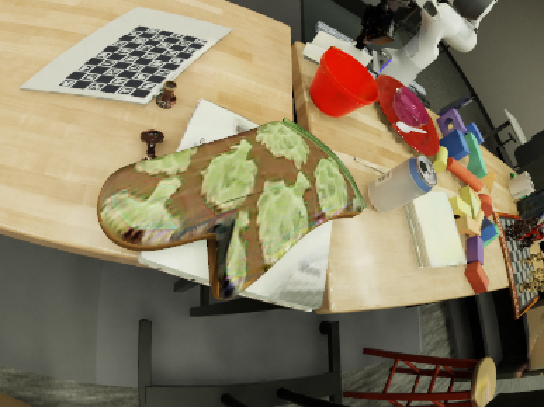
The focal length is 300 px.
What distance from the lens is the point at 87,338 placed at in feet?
3.15

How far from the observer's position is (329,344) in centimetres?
135.6

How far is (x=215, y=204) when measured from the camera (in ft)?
0.95

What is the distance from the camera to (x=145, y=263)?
283 millimetres

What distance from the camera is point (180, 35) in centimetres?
45.3

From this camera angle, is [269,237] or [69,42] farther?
[69,42]

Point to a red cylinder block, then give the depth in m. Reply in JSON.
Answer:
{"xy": [477, 183], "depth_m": 0.725}

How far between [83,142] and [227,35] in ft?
1.18

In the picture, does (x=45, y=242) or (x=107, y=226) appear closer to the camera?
(x=107, y=226)

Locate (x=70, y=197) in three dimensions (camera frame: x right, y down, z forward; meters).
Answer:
(-0.233, -0.006, 0.290)

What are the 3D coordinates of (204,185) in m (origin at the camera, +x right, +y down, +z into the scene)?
(-0.067, -0.017, 0.291)

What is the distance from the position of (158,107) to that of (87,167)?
137 millimetres

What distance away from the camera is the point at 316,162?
388 millimetres

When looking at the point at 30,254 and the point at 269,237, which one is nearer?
the point at 269,237

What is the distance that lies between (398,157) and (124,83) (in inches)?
22.40

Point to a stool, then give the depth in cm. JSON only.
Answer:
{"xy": [482, 371], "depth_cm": 88.4}

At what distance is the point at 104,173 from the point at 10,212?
130 mm

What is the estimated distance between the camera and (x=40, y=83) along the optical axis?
302 millimetres

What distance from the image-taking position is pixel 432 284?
1.732 ft
